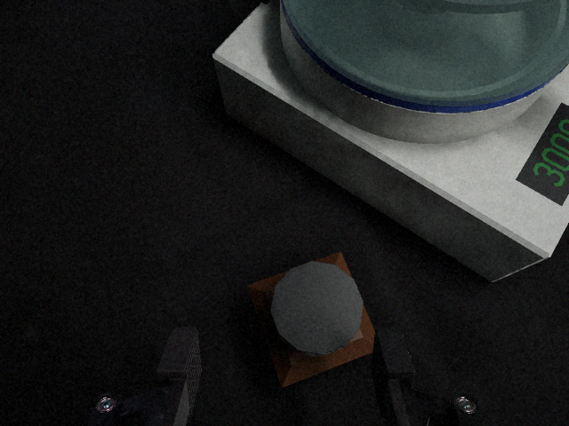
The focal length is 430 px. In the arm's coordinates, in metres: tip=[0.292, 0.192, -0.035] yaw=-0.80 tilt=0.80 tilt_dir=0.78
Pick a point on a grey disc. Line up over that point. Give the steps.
Grey disc: pixel (321, 304)
Going straight down, the gripper lands at: (286, 360)
Offset right in the picture ~ 0.013 m
Offset up in the picture ~ 0.019 m
Picture right, in the arm's axes = (cos(yaw), sin(yaw)) = (cos(-0.80), sin(-0.80)) = (0.697, -0.717)
Picture up, in the arm's axes = (-sin(yaw), cos(yaw)) = (0.717, 0.697)
Move = offset right * picture right + offset up * picture up = 0.013 * (0.697, -0.717) + 0.019 * (0.717, 0.697) = (0.023, 0.004) m
New position = tip + move = (0.292, 0.192) + (0.023, 0.004) = (0.315, 0.196) m
Length of the move = sqrt(0.023**2 + 0.004**2) = 0.023 m
Lined up before the move (within 0.02 m)? 0.023 >= 0.02, so no
